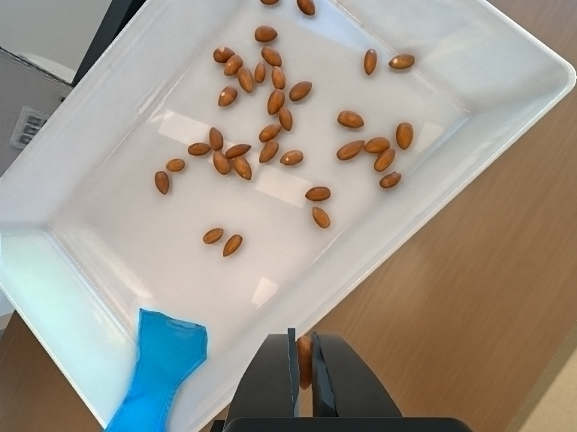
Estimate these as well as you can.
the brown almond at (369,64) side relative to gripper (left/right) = right
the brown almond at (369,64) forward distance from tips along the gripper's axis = 50 millimetres
